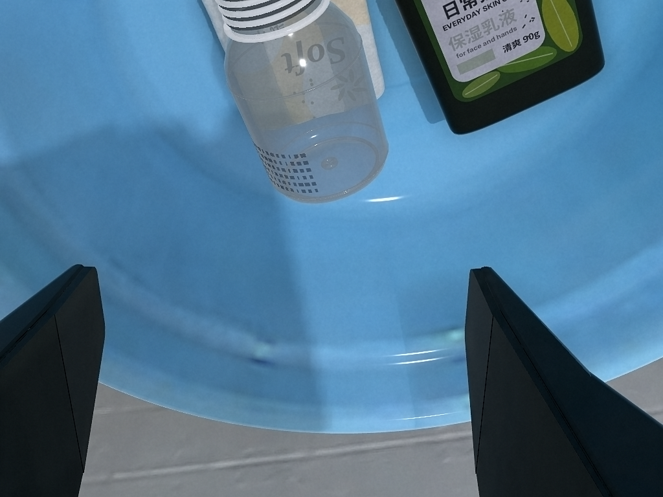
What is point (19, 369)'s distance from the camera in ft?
0.223

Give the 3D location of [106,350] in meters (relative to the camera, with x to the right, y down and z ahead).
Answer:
(-0.068, 0.031, 0.186)

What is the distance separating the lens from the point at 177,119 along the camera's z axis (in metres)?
0.228

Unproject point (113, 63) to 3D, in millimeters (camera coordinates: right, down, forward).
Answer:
(-72, -61, 203)

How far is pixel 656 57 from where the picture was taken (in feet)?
0.718

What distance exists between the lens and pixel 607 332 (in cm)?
22.3

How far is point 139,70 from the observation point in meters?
0.213

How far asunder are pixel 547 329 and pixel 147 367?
15.3cm

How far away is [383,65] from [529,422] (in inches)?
7.40

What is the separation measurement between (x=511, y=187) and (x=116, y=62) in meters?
0.160

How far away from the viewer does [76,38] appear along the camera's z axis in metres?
0.182

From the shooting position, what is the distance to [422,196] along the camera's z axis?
26.8 centimetres

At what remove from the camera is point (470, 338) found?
0.289 feet

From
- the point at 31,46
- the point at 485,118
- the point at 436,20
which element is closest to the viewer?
the point at 31,46

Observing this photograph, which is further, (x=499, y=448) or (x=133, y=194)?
(x=133, y=194)

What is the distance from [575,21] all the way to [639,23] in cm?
3.9

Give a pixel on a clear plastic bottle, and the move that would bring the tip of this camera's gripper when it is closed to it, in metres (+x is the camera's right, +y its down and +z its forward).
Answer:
[292,79], offset (-0.004, -0.061, 0.075)

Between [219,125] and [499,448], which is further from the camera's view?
[219,125]
